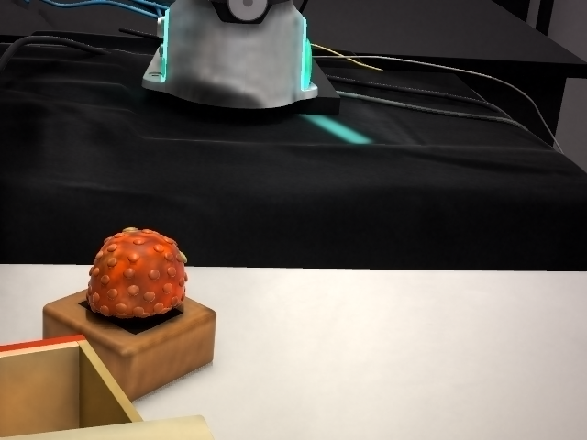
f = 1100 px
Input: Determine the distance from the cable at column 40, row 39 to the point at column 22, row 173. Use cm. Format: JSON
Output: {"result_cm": 30.3}
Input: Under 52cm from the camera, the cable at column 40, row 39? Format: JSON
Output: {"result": false}
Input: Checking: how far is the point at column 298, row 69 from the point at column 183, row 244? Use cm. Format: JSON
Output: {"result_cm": 29.4}
